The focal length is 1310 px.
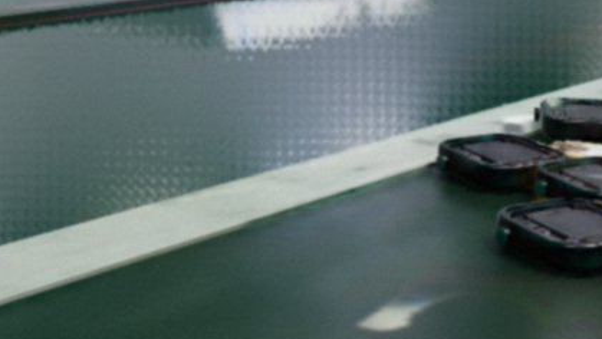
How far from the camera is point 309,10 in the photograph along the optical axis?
91.9 centimetres

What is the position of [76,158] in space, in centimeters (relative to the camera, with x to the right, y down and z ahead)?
(-9.1, -0.4, 54.0)

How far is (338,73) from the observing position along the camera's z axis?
0.713 m

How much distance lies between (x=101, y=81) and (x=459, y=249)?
30.8 cm

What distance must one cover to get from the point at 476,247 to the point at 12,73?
348 millimetres

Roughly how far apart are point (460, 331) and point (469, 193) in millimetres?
133

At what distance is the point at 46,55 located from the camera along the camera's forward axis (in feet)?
2.448

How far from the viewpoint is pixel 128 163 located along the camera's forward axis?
1.755 feet

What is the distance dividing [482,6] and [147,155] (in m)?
0.469

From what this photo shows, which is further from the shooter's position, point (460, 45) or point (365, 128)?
point (460, 45)

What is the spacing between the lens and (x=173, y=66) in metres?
0.722

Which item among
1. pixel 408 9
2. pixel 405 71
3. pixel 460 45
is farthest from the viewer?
pixel 408 9

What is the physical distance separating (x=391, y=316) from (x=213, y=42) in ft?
1.470

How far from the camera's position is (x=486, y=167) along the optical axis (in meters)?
0.486

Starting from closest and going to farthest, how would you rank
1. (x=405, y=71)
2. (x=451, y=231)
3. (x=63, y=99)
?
(x=451, y=231)
(x=63, y=99)
(x=405, y=71)

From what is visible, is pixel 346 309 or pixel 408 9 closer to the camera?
pixel 346 309

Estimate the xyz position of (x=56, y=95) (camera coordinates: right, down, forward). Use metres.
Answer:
(-0.119, -0.036, 0.650)

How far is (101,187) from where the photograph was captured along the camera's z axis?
502 mm

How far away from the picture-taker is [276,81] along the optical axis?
692 millimetres

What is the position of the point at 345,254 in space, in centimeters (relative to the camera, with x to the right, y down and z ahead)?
(1.4, 2.7, 42.0)

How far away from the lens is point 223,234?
1.436 feet

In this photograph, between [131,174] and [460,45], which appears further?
[460,45]

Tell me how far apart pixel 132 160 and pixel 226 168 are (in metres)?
0.040
